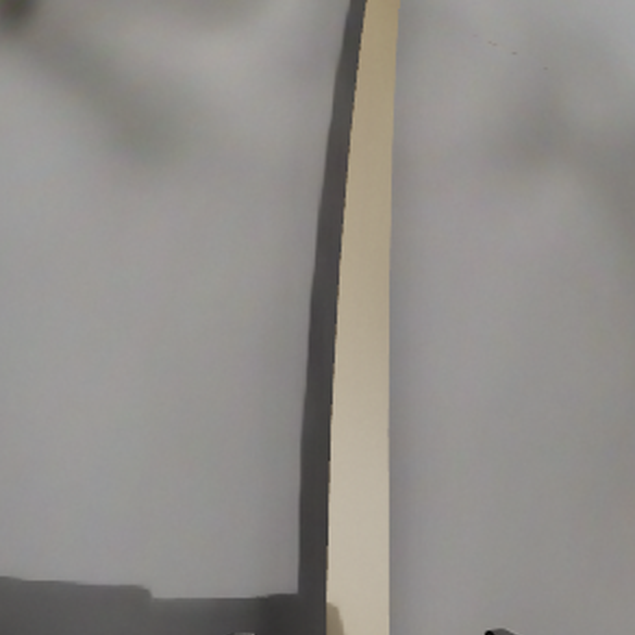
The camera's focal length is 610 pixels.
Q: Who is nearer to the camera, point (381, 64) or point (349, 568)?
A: Point (349, 568)
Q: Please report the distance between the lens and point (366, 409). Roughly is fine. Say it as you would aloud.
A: Four inches
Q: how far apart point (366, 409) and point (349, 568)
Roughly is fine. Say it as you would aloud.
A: One inch
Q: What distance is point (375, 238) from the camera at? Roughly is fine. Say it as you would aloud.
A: Five inches
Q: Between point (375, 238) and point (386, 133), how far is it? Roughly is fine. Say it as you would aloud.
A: One inch
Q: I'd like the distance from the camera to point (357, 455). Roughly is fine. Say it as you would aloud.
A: Four inches
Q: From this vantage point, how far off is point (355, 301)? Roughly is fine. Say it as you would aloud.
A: Five inches
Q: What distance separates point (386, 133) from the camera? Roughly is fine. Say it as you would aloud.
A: Five inches
